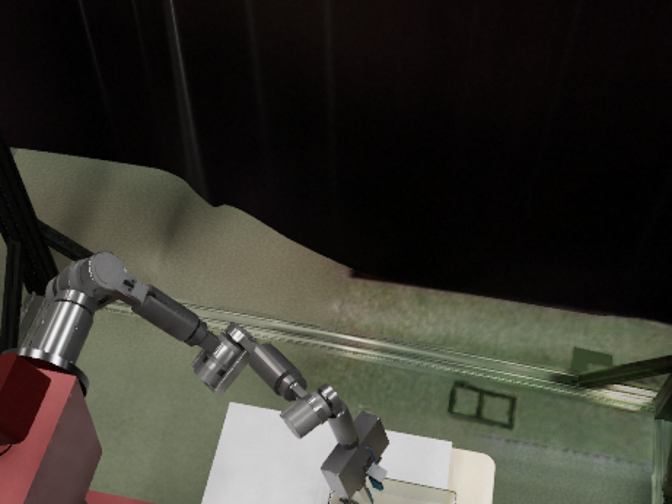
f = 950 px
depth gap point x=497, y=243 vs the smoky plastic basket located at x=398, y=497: 0.84 meters
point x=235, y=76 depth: 2.80 meters
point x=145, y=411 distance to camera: 2.81 meters
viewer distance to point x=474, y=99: 2.42 meters
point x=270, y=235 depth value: 3.24 meters
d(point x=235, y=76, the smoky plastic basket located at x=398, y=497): 1.38 meters
